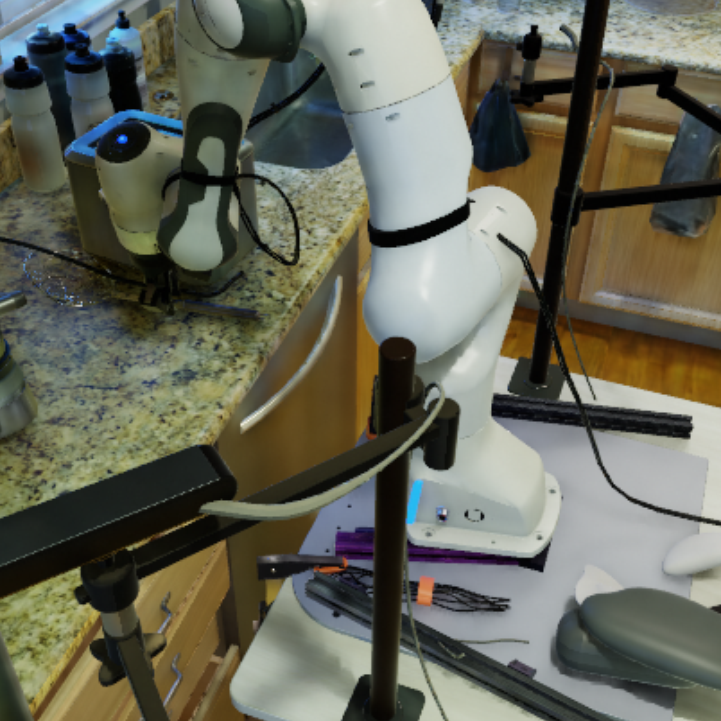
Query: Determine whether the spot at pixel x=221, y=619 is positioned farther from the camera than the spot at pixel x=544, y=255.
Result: no
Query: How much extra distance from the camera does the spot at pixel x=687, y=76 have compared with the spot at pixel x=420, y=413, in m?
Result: Approximately 1.68 m.
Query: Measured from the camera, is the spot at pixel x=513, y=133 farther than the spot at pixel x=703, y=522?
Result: yes
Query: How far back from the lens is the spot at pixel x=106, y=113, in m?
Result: Somewhere near 1.81 m.
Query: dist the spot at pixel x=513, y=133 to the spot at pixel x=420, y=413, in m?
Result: My estimate is 1.99 m.
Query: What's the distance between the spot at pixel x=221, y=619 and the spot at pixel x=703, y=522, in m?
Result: 0.85 m
